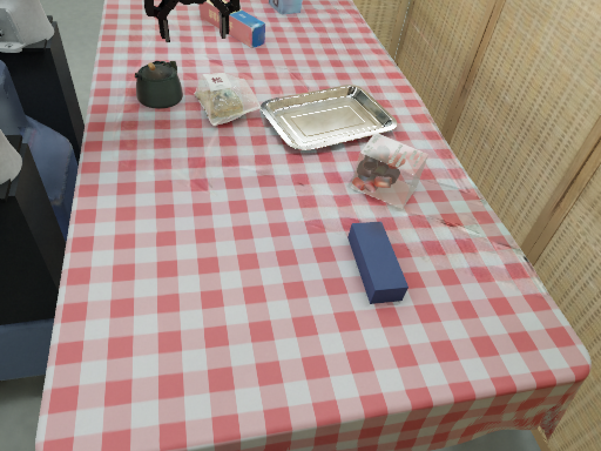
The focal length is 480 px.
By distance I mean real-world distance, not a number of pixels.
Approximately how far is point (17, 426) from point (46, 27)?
3.209ft

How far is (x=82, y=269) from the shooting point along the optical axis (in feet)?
2.24

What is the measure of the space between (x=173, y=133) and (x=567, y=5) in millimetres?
887

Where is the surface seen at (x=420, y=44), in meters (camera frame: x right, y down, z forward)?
(0.425, -0.640, 1.693)

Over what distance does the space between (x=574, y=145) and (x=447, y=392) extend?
0.72 metres

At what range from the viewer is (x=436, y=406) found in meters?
0.60

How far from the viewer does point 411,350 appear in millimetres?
645

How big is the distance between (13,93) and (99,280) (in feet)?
2.02

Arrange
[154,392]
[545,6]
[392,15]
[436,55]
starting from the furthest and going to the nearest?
[392,15] > [436,55] > [545,6] > [154,392]

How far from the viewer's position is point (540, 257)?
119.1cm

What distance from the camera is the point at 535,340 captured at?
2.220 ft

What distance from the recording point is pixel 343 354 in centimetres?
63.2

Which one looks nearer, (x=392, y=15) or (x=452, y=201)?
(x=452, y=201)

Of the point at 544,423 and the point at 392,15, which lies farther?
the point at 392,15

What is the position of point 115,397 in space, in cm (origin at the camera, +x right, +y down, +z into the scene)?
(-21.7, 20.2, 56.3)

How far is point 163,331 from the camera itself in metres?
0.63

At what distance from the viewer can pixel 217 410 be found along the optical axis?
0.56 meters
